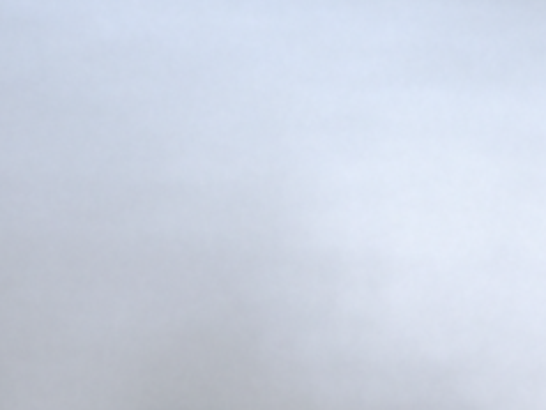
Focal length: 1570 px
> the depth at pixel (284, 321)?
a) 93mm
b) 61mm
a)
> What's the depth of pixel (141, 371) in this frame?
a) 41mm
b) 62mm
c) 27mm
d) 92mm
d)
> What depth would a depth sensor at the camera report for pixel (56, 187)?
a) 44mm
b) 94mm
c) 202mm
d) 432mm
b)
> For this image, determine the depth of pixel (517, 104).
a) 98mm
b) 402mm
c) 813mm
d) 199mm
a)
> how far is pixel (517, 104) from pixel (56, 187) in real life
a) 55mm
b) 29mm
b)
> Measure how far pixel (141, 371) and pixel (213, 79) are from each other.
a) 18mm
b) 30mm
a)
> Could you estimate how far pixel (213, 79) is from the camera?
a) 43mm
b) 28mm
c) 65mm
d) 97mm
d)
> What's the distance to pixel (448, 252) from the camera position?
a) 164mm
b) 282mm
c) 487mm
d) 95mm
d)
